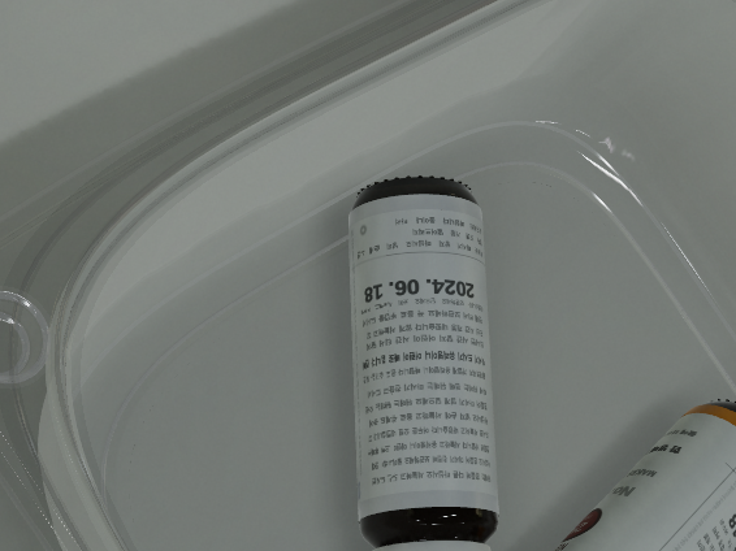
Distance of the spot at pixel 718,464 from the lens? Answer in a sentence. The estimated depth of the spot at pixel 718,464 from the camera is 38.8 centimetres.
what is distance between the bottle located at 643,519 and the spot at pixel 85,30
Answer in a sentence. As the crow flies, the bottle located at 643,519 to the spot at pixel 85,30 is 13.1 centimetres.
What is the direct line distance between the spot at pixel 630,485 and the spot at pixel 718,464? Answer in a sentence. The distance of the spot at pixel 630,485 from the spot at pixel 718,464 is about 1.6 centimetres.
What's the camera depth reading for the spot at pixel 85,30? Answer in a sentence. In this image, the depth of the spot at pixel 85,30 is roughly 38.3 centimetres.
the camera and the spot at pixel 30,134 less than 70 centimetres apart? Yes.
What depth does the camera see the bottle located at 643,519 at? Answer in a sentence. The camera sees the bottle located at 643,519 at a depth of 37.9 centimetres.
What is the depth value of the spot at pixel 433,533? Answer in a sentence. The estimated depth of the spot at pixel 433,533 from the camera is 36.1 centimetres.
